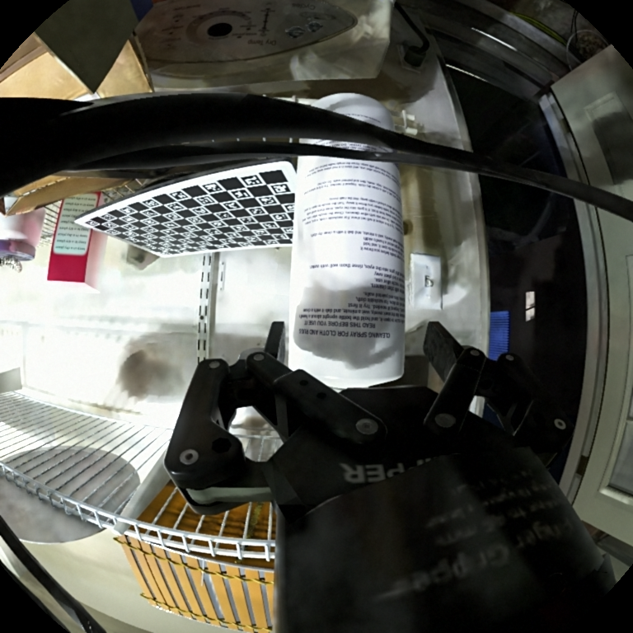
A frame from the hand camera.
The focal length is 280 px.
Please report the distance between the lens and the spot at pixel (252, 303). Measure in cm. roughly 52 cm
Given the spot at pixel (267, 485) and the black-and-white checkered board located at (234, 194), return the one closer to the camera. the spot at pixel (267, 485)
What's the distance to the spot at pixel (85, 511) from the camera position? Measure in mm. roughly 178 mm
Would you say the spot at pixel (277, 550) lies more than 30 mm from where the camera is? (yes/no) yes
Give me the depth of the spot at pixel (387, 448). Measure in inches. roughly 3 in
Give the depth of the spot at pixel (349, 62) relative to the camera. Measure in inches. roughly 11 in
